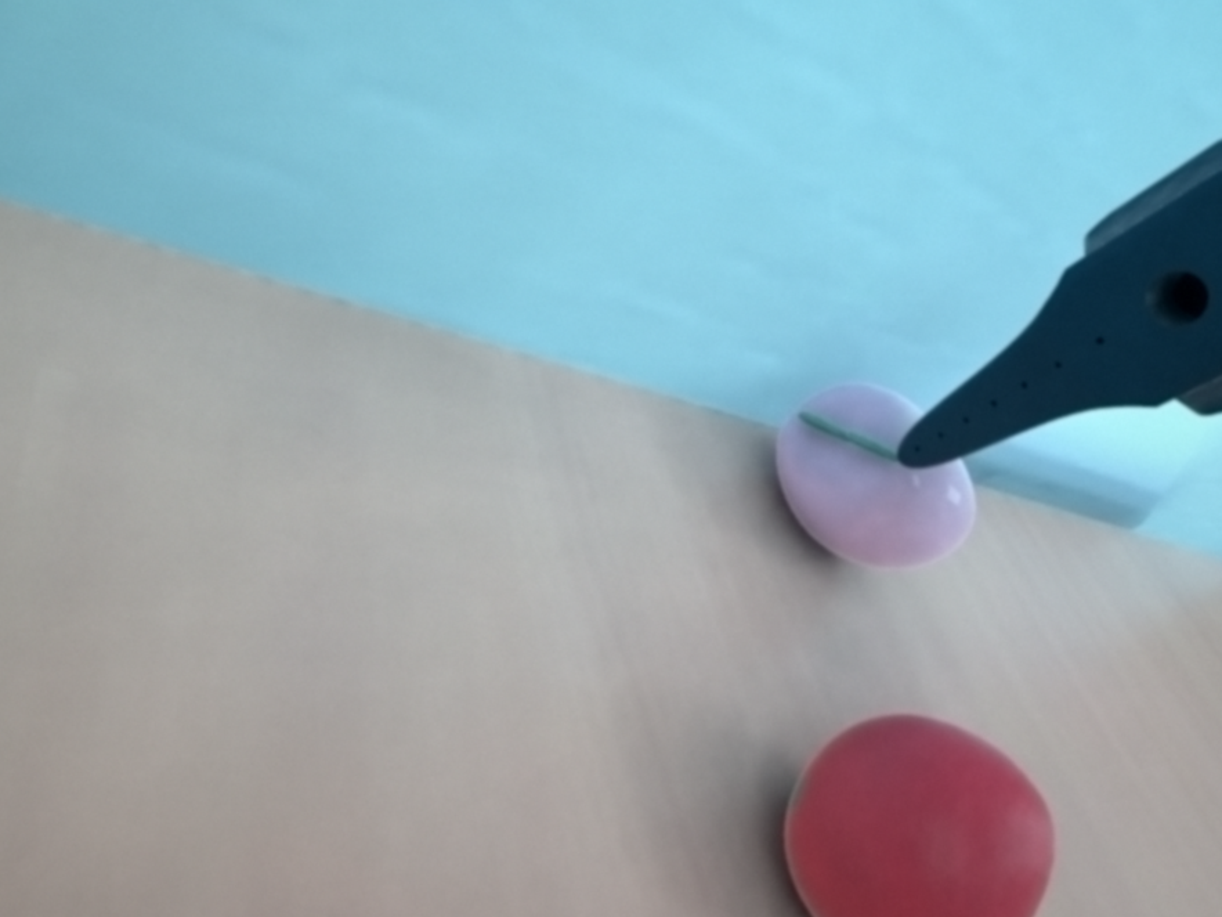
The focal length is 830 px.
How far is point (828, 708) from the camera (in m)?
0.226
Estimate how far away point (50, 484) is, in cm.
13.4
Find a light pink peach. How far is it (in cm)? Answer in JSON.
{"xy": [845, 502], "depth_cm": 24.9}
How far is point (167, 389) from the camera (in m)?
0.159
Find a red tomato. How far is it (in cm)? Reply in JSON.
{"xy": [904, 819], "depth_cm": 15.8}
